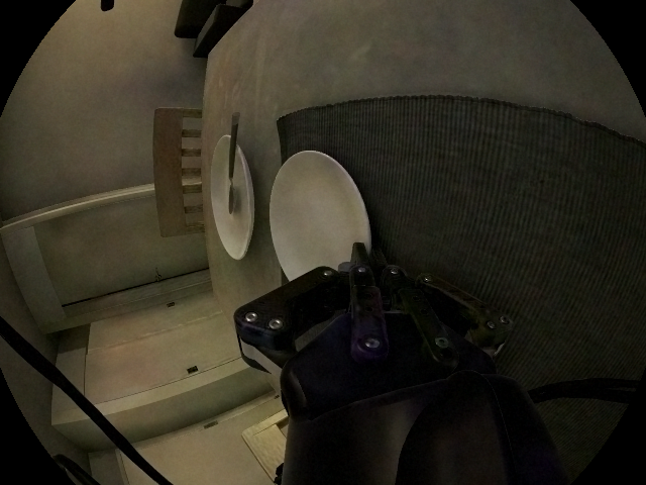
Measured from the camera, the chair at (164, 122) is twenty-one inches away.
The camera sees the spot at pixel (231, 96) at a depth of thirteen inches.
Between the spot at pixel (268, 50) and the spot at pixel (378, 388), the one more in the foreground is the spot at pixel (378, 388).
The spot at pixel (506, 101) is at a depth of three inches.
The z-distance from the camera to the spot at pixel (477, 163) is four inches.
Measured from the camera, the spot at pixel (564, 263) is three inches away.
